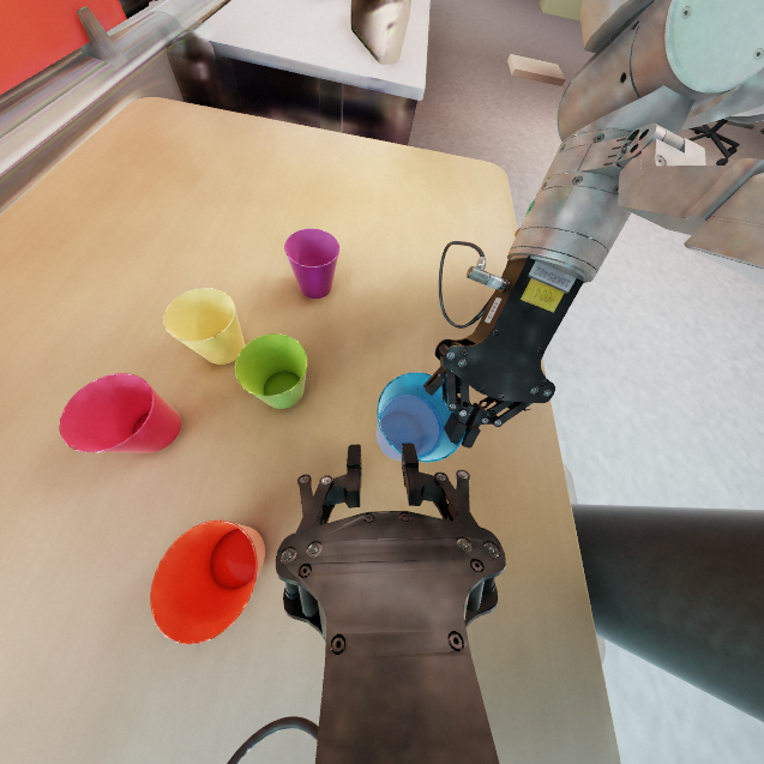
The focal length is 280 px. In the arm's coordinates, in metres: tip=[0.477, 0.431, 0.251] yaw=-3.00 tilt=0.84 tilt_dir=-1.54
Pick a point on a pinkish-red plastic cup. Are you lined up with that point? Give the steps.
Pinkish-red plastic cup: at (83, 422)
Spot straight below the gripper: (358, 476)
Offset right in the picture ≈ -0.272 m
Offset up in the picture ≈ 0.048 m
Picture right, in the arm's axes = (cos(yaw), sin(yaw)) = (cos(-3.00), sin(-3.00)) = (-0.990, -0.141)
Picture up, in the arm's axes = (-sin(yaw), cos(yaw)) = (0.141, -0.990)
Move = offset right × picture right + offset up × picture up = -0.272 × (-0.990, -0.141) + 0.048 × (0.141, -0.990) = (0.276, -0.009) m
Goal = tip + move = (0.477, 0.431) + (0.276, -0.009) = (0.753, 0.422) m
Length of the move = √(0.276² + (-0.009)²) = 0.276 m
Lined up (within 0.02 m)? 0.276 ≥ 0.02, so no
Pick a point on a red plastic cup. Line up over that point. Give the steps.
Red plastic cup: at (211, 566)
Spot straight below the gripper: (358, 476)
Offset right in the picture ≈ -0.148 m
Offset up in the picture ≈ -0.080 m
Picture right, in the arm's axes = (cos(yaw), sin(yaw)) = (cos(-3.00), sin(-3.00)) = (-0.990, -0.141)
Picture up, in the arm's axes = (-sin(yaw), cos(yaw)) = (0.141, -0.990)
Move = offset right × picture right + offset up × picture up = -0.148 × (-0.990, -0.141) + (-0.080) × (0.141, -0.990) = (0.135, 0.100) m
Goal = tip + move = (0.477, 0.431) + (0.135, 0.100) = (0.612, 0.531) m
Length of the move = √(0.135² + 0.100²) = 0.168 m
Lined up to begin with (within 0.02 m)? 0.168 ≥ 0.02, so no
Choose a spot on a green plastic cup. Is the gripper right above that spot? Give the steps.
Green plastic cup: at (286, 367)
Spot straight below the gripper: (358, 476)
Offset right in the picture ≈ -0.098 m
Offset up in the picture ≈ 0.133 m
Picture right, in the arm's axes = (cos(yaw), sin(yaw)) = (cos(-3.00), sin(-3.00)) = (-0.990, -0.141)
Picture up, in the arm's axes = (-sin(yaw), cos(yaw)) = (0.141, -0.990)
Move = offset right × picture right + offset up × picture up = -0.098 × (-0.990, -0.141) + 0.133 × (0.141, -0.990) = (0.116, -0.118) m
Goal = tip + move = (0.477, 0.431) + (0.116, -0.118) = (0.593, 0.313) m
Length of the move = √(0.116² + (-0.118)²) = 0.165 m
Lined up (within 0.02 m)? 0.165 ≥ 0.02, so no
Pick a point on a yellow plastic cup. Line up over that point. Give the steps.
Yellow plastic cup: at (204, 320)
Spot straight below the gripper: (358, 476)
Offset right in the picture ≈ -0.205 m
Offset up in the picture ≈ 0.189 m
Picture right, in the arm's axes = (cos(yaw), sin(yaw)) = (cos(-3.00), sin(-3.00)) = (-0.990, -0.141)
Picture up, in the arm's axes = (-sin(yaw), cos(yaw)) = (0.141, -0.990)
Move = offset right × picture right + offset up × picture up = -0.205 × (-0.990, -0.141) + 0.189 × (0.141, -0.990) = (0.230, -0.158) m
Goal = tip + move = (0.477, 0.431) + (0.230, -0.158) = (0.707, 0.273) m
Length of the move = √(0.230² + (-0.158)²) = 0.279 m
Lined up to begin with (within 0.02 m)? 0.279 ≥ 0.02, so no
